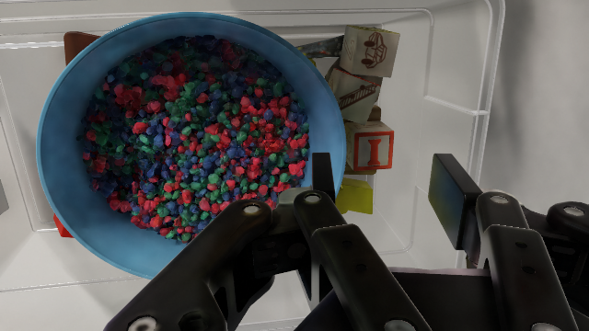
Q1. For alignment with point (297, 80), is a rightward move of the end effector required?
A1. No.

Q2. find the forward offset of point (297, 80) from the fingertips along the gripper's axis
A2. 9.7 cm.

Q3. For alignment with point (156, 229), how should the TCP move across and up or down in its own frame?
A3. Left 13.4 cm, down 8.4 cm.

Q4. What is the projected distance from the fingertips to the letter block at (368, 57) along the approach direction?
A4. 12.8 cm.

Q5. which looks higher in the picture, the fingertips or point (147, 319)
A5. The fingertips.

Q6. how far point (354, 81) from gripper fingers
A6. 12.6 cm.

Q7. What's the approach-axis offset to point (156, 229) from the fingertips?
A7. 8.1 cm.

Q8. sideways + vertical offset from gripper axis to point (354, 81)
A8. Right 0.2 cm, up 1.1 cm.

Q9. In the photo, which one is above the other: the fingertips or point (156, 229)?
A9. The fingertips.

